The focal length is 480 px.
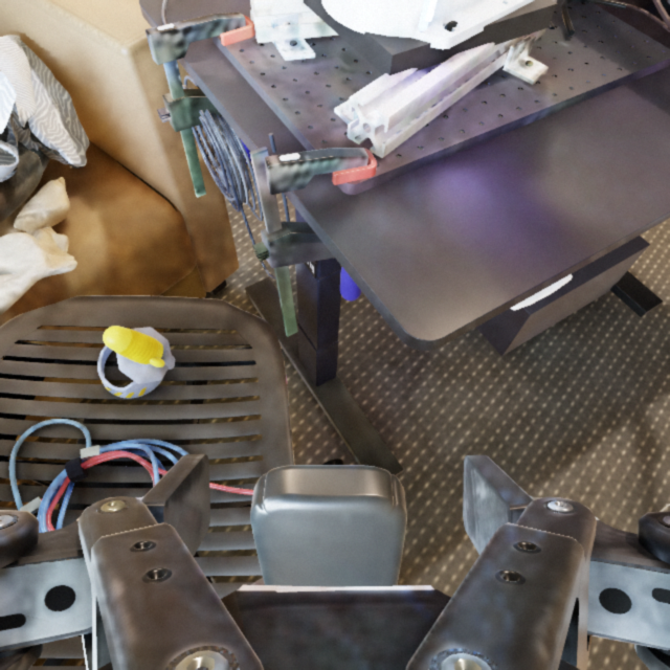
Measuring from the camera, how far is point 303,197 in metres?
0.438

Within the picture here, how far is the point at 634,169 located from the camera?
47.6 cm

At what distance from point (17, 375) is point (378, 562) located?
63.7cm

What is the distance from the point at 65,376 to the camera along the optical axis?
0.635 m

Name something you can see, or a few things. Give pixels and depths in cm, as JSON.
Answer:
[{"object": "white ringed gadget", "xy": [151, 358], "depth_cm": 57.4}, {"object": "crumpled patterned cloth", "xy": [31, 97], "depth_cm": 70.8}]

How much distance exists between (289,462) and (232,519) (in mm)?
90

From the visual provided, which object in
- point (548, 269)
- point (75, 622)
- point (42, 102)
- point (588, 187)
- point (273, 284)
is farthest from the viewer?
point (273, 284)

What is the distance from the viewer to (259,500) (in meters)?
0.156

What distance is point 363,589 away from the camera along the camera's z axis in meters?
0.072

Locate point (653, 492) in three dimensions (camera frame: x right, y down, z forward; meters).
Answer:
(0.670, 0.331, 1.018)

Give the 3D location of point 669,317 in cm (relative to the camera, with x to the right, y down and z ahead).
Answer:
(86.6, -4.5, 125.5)

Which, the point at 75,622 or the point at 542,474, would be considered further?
the point at 542,474

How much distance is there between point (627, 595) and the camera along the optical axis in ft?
0.280

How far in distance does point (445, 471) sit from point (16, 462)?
758mm

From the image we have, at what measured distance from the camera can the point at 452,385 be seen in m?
1.104

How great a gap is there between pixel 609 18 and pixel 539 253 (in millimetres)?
413

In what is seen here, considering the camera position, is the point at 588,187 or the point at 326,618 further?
the point at 588,187

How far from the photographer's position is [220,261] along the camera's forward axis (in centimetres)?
109.2
